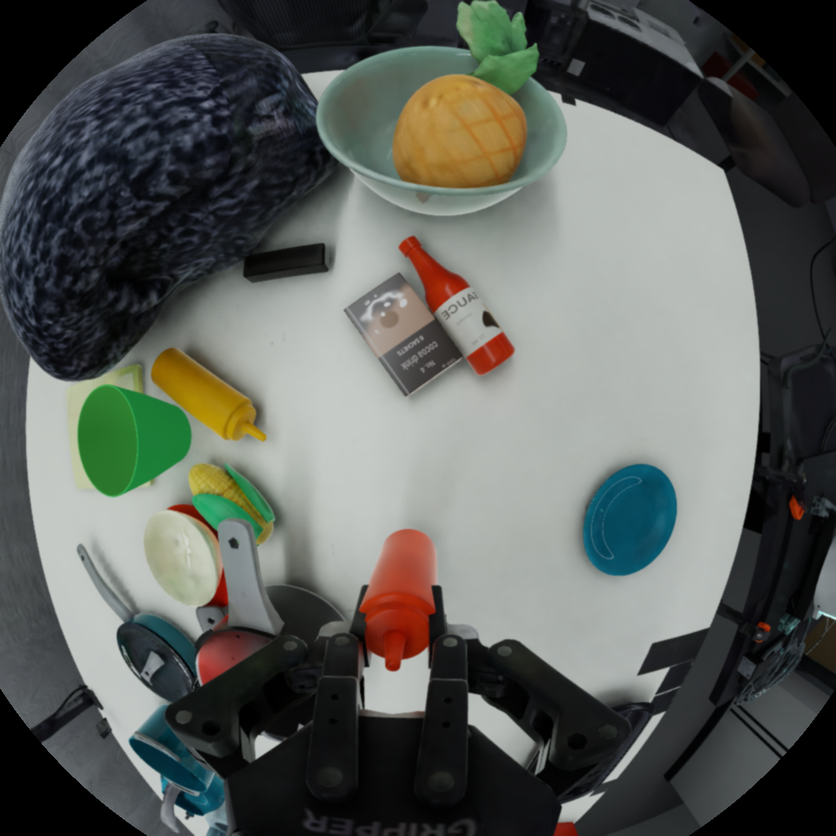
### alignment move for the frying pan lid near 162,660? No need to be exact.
left by 26 cm / down by 17 cm

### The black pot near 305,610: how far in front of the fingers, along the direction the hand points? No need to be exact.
6 cm

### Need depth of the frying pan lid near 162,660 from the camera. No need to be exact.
22 cm

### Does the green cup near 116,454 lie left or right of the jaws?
left

